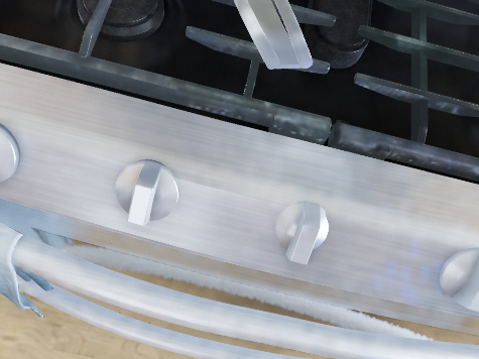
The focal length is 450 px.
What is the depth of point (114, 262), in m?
0.51
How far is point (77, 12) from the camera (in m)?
0.43
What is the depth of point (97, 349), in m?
1.11
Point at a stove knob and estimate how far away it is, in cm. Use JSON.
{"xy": [142, 200], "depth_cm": 32.4}
